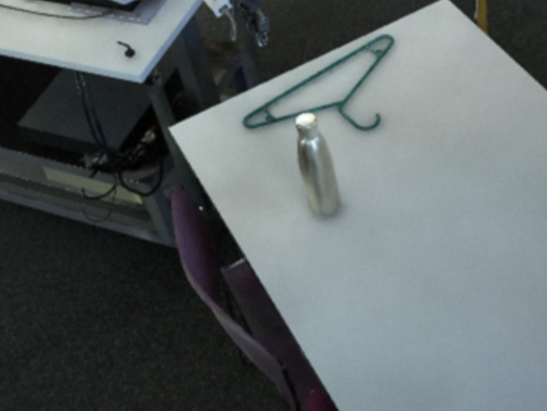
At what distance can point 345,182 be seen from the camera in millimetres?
2153

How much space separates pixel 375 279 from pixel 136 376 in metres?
1.079

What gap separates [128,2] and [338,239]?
3.153ft

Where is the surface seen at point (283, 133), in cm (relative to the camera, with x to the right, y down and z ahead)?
(2.1, -16.1, 228.3)

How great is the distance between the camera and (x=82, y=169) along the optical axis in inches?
115.65

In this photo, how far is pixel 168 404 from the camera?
275.4cm

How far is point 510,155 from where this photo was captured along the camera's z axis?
2.115 metres

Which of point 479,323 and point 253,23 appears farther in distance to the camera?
point 253,23

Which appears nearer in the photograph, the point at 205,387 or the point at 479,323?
the point at 479,323

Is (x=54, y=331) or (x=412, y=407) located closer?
(x=412, y=407)

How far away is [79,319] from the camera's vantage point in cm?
299.7

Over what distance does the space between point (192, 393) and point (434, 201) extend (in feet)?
3.322

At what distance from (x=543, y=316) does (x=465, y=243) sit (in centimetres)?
21.7

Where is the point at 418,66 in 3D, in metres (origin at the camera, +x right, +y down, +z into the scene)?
(0.330, -0.317, 2.341)

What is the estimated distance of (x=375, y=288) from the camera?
1964 millimetres

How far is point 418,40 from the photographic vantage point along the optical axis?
2396 mm

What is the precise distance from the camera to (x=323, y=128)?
2268 mm
